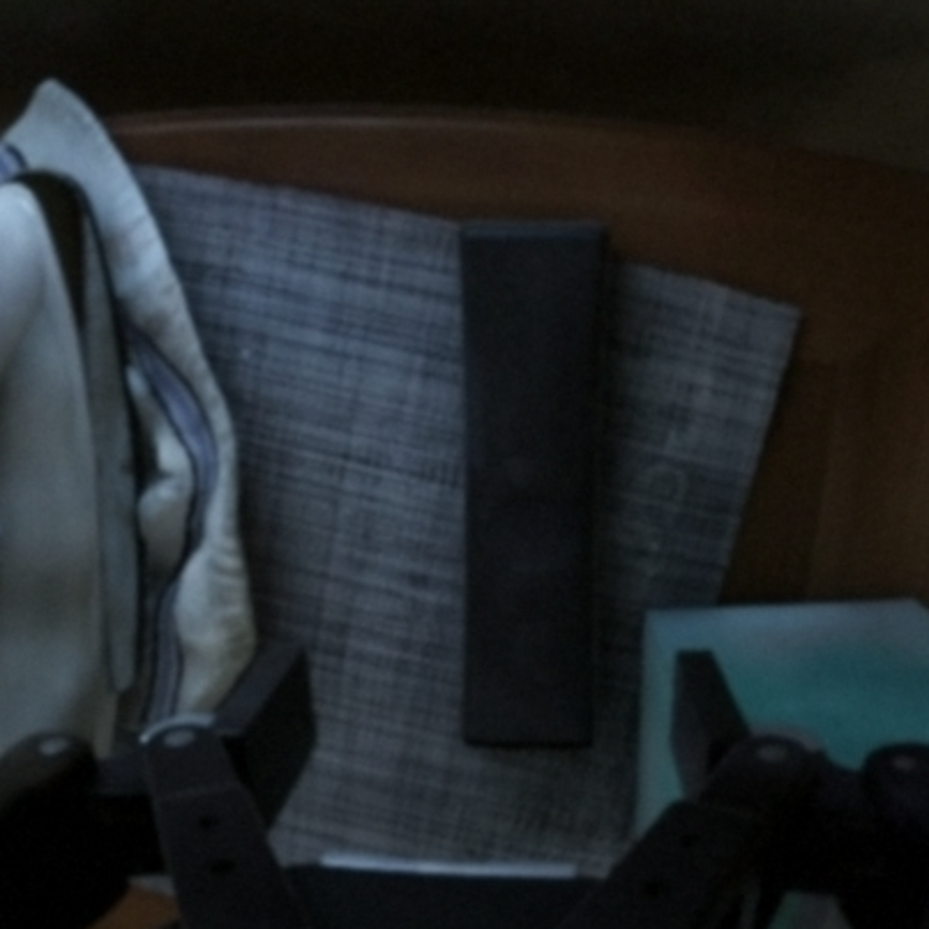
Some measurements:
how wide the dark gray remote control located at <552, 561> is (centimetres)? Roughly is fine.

About 5 cm.

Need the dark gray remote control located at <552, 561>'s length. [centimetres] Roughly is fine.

Maybe 11 cm.

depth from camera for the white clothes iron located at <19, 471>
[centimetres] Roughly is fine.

Estimated at 24 cm.

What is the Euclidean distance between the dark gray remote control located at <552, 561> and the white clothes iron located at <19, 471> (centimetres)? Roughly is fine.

19 cm

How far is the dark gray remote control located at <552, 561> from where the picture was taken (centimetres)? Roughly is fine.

Estimated at 28 cm.

